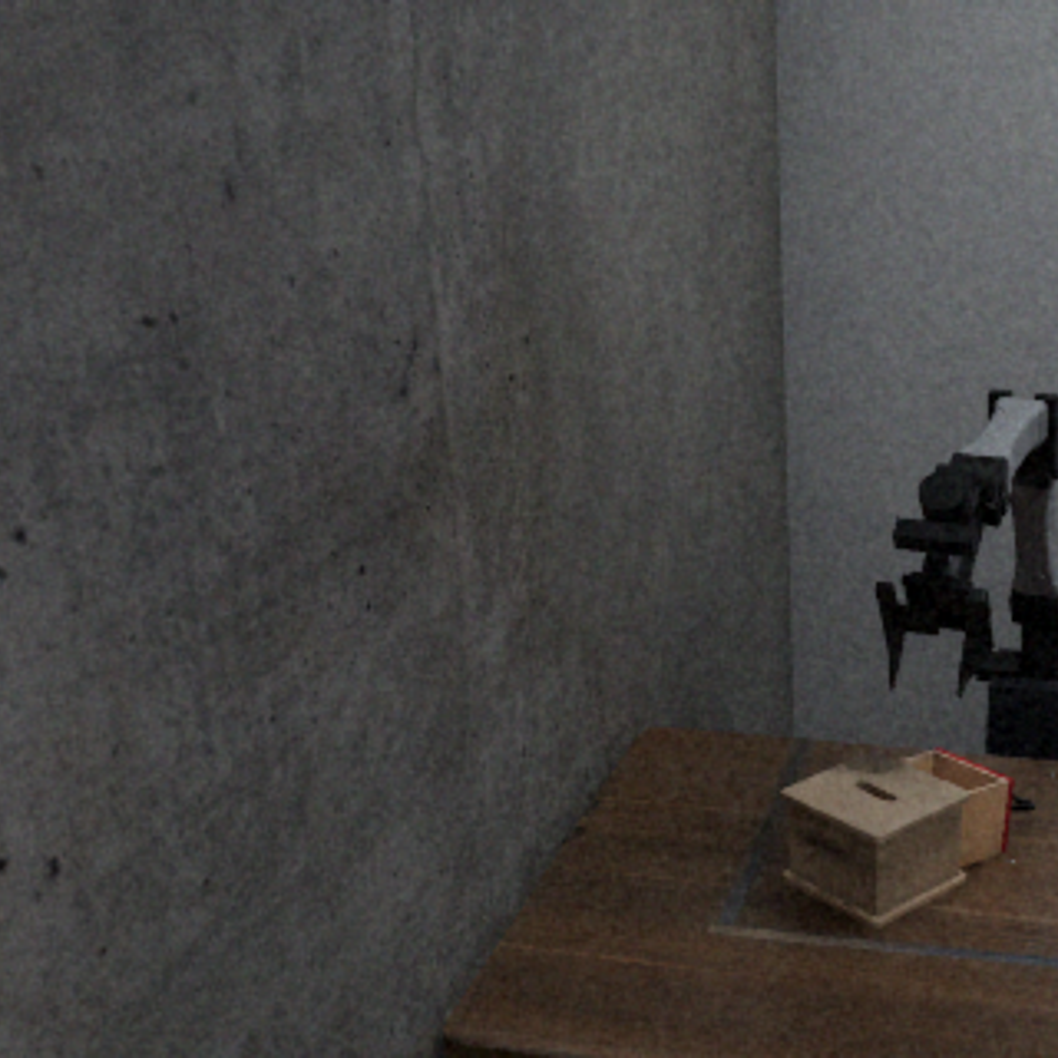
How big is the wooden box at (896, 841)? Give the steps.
Real span ≈ 18.9 cm
Endpoints: (790, 833), (961, 846)
Span in the image = √((961 - 790)² + (846 - 833)²) = 171 px
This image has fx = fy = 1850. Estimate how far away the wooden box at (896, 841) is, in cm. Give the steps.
Distance = focal length · real span / span in the image = 1850 · 18.9 / 171 = 204.5 cm
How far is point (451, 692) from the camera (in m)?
1.81
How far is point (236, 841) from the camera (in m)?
1.42
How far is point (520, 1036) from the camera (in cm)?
178.4
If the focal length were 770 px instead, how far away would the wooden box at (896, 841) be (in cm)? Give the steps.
Distance = focal length · real span / span in the image = 770 · 18.9 / 171 = 85.1 cm
